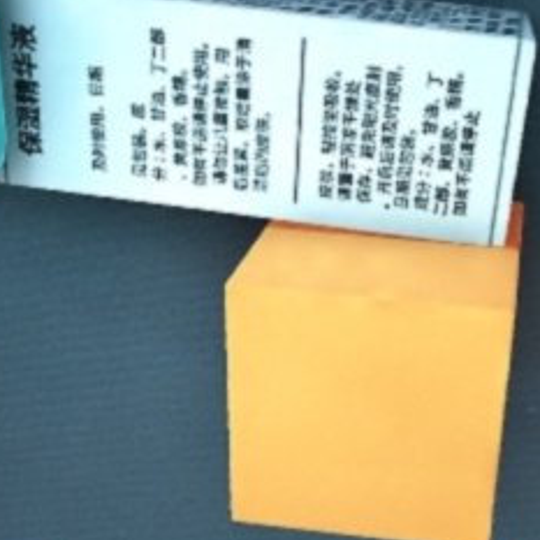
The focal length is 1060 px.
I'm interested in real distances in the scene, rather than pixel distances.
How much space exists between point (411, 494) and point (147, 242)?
0.065 m

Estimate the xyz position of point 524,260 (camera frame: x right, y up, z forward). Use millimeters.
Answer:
(38, 1, 155)

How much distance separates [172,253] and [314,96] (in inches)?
1.87

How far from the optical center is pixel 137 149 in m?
0.137

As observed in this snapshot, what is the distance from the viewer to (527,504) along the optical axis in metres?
0.170

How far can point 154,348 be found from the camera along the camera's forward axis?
0.577ft

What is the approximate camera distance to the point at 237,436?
12.7 centimetres

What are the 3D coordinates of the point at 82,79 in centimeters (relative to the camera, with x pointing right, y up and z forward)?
(-2.3, 2.3, 13.5)

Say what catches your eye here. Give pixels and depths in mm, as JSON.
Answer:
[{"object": "white carton", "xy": [172, 107], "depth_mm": 134}]

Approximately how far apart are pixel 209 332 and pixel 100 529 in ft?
0.160

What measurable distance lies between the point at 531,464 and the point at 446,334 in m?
0.062

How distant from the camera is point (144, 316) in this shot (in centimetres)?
17.4

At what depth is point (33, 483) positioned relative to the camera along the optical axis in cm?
19.4

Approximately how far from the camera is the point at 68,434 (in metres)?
0.188

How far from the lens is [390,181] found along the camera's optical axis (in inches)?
5.15
